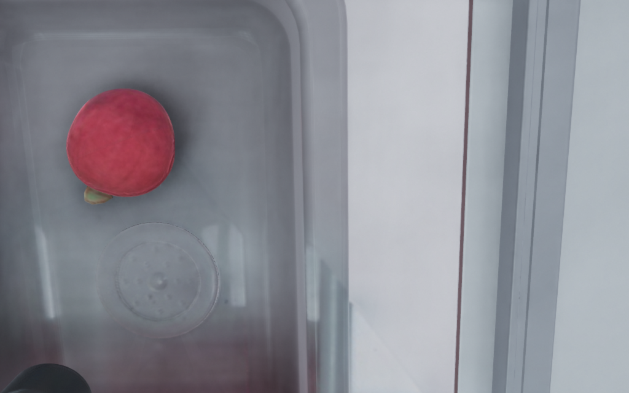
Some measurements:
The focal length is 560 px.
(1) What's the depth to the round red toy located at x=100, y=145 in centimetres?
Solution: It's roughly 22.5 cm from the lens.
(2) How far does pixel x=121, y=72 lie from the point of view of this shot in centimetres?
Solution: Approximately 26.3 cm.
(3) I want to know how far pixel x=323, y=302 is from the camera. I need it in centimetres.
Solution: The depth is 22.1 cm.
